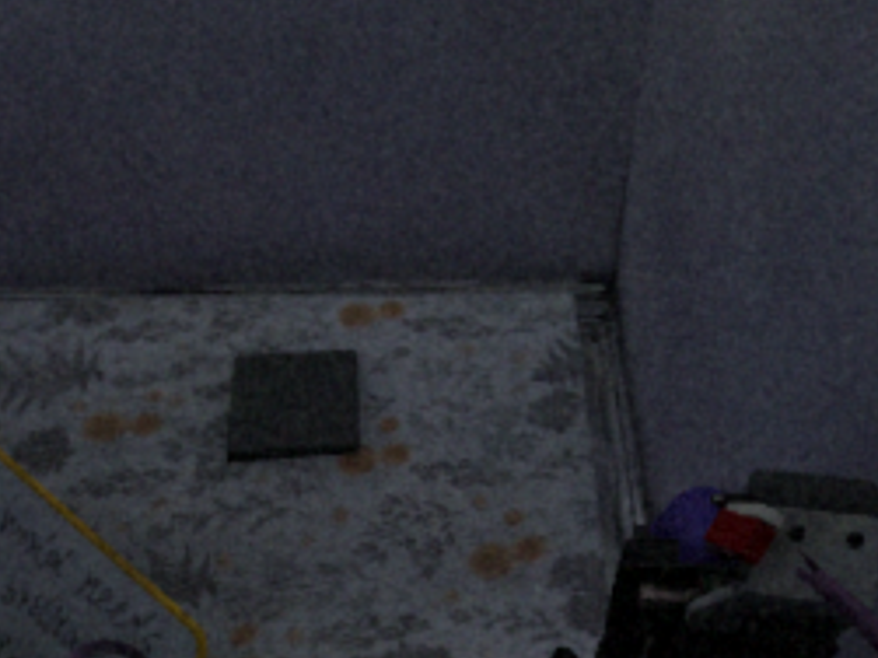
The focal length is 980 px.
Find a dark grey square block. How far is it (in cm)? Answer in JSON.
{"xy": [313, 414], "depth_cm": 101.4}
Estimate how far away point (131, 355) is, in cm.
106.4
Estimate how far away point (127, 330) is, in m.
1.083
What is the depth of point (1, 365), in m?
1.044
